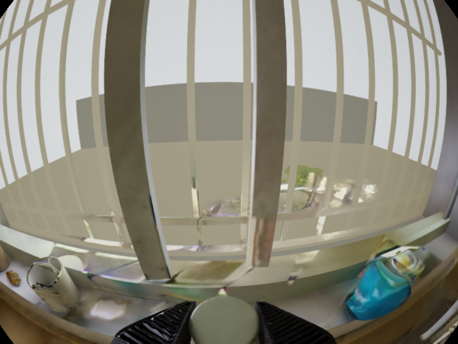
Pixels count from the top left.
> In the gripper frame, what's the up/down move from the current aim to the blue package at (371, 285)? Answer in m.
The blue package is 0.127 metres down.
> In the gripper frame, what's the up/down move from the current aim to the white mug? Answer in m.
The white mug is 0.139 metres down.
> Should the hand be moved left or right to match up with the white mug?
My answer: left.
